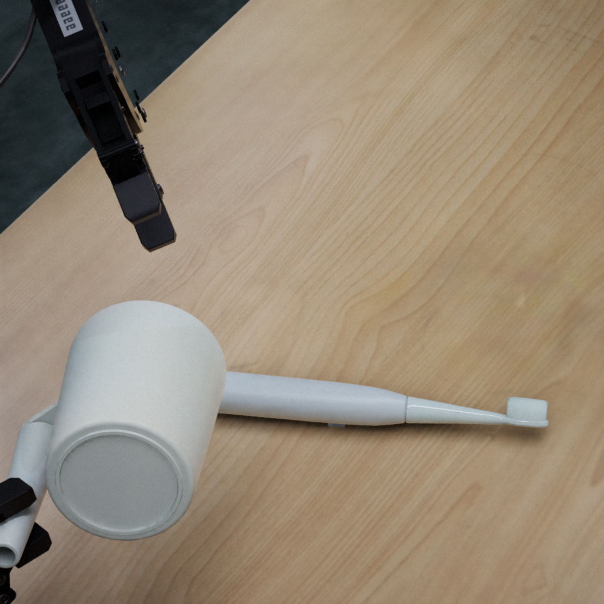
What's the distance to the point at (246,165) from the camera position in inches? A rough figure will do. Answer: 47 in
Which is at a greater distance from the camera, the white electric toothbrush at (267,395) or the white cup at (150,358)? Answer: The white electric toothbrush
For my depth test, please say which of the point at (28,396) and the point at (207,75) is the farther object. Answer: The point at (207,75)
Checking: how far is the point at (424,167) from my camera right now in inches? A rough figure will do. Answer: 46 in
